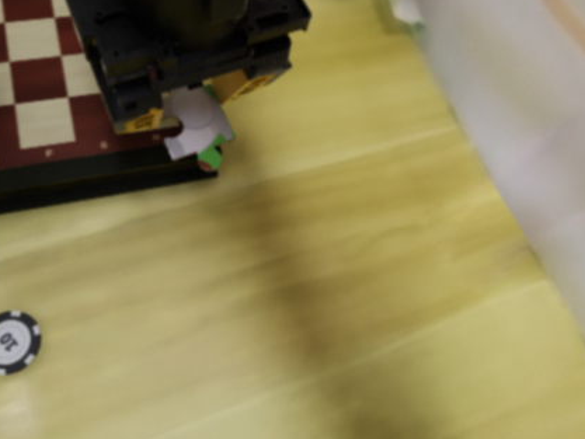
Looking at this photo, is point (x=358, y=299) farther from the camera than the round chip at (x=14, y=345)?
Yes
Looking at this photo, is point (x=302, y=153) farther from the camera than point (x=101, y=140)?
Yes
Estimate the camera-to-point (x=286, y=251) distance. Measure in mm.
Approx. 407mm
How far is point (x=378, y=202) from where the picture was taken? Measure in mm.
Approx. 435mm
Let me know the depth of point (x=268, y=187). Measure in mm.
Approx. 421mm
